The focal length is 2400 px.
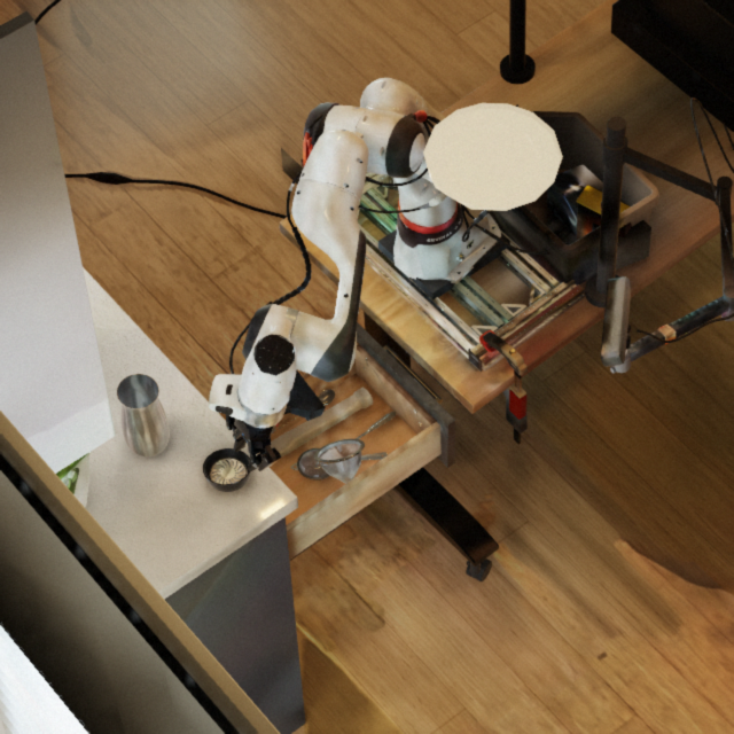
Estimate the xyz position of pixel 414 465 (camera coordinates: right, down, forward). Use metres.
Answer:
(0.094, 0.193, 4.725)

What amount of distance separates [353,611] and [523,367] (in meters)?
0.893

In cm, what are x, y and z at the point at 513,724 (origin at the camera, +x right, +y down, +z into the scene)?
(30.9, 75.6, 508.3)

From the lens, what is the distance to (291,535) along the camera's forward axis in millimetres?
4578

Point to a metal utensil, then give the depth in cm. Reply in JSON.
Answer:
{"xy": [344, 465], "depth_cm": 466.5}

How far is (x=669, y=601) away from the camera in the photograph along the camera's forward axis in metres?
5.244

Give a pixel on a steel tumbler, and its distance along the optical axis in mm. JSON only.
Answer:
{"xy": [137, 414], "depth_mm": 4290}

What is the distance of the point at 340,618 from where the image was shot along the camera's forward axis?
523.9 centimetres

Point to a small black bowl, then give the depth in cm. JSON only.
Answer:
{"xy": [225, 455], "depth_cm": 438.6}

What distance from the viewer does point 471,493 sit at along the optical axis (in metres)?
5.415

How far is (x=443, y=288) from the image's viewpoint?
4746 mm

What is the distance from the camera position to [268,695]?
4.879m

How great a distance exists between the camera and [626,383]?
18.301 ft

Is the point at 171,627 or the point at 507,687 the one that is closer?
the point at 171,627

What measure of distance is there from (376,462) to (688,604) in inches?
37.99

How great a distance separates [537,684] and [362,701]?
1.228 ft

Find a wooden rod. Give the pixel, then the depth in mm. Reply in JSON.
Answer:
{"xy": [302, 437], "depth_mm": 4749}

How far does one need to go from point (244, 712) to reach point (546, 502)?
2692 millimetres

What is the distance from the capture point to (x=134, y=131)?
6.056 meters

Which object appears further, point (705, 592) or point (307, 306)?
point (307, 306)
